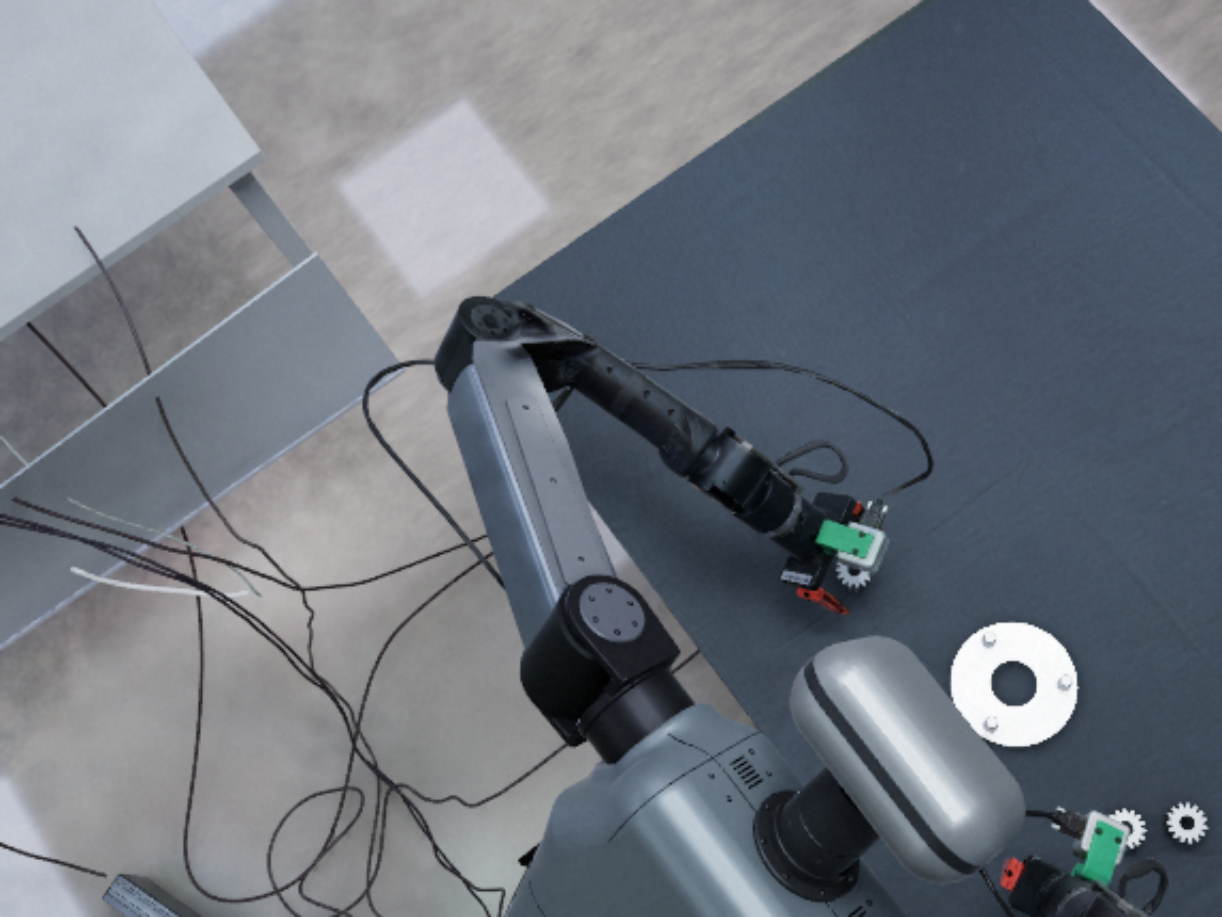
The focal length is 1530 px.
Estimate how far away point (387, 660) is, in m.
2.70
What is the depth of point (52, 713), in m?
2.73
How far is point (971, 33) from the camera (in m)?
1.94
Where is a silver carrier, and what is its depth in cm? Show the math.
Location: (1033, 724)
Opposite edges: (951, 684), (1076, 684)
Apparent span = 1076 − 951 = 125 px
Physical span ≈ 13.6 cm
Distance from the camera = focal length × physical span / apparent span = 1530 × 13.6 / 125 = 166.5 cm
